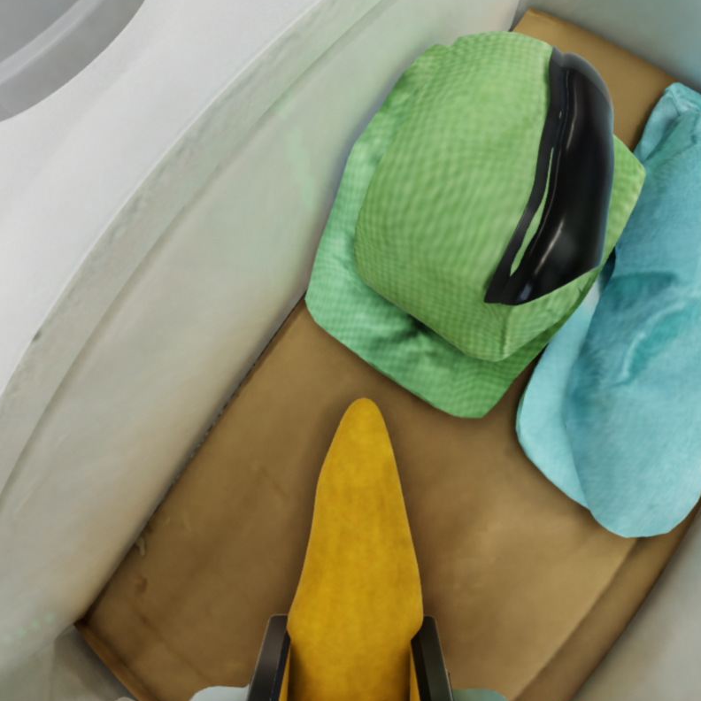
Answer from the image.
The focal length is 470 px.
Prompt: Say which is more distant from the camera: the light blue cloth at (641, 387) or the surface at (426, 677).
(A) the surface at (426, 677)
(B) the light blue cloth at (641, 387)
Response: (B) the light blue cloth at (641, 387)

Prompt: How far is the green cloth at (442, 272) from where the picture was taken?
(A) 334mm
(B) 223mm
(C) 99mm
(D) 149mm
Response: (C) 99mm

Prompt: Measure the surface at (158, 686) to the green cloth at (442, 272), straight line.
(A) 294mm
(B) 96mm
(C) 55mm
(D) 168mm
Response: (D) 168mm

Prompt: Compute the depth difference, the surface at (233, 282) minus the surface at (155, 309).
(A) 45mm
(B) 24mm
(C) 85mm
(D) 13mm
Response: (B) 24mm

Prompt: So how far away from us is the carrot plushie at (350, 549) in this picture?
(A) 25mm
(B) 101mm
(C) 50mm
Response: (B) 101mm

